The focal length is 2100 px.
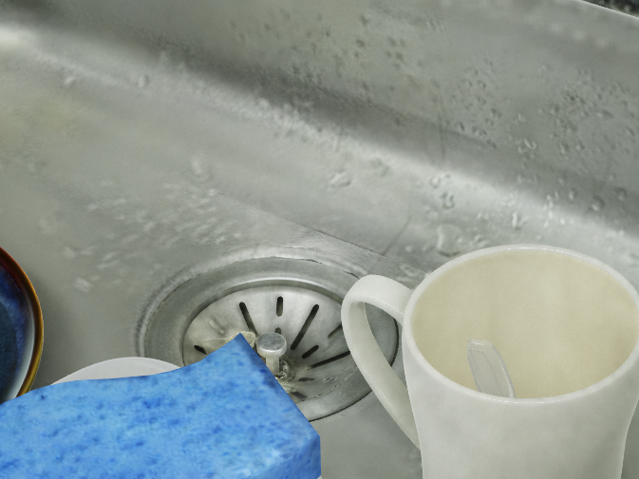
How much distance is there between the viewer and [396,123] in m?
1.017

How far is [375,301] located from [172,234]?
21.8 cm

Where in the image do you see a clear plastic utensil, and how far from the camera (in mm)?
(494, 369), 735 mm

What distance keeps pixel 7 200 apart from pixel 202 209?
9.7 cm

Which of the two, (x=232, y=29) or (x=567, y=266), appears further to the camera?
(x=232, y=29)

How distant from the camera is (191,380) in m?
0.808

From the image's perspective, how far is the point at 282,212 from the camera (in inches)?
40.12

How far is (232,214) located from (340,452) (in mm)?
169

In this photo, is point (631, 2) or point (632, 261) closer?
point (631, 2)

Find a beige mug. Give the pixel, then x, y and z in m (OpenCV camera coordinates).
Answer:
[556,428], at (0.087, 0.069, 0.766)

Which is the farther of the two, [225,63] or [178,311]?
[225,63]

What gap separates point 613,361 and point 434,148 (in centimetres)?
21.1

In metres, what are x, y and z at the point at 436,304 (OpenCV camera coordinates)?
(0.046, 0.026, 0.827)

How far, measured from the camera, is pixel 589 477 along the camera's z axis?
0.796 meters

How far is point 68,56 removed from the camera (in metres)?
1.103

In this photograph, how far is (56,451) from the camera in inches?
30.62

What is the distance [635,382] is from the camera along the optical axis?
2.557 ft

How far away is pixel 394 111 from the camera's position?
101.3cm

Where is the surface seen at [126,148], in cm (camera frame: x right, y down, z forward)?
(-9.7, -4.6, 106.1)
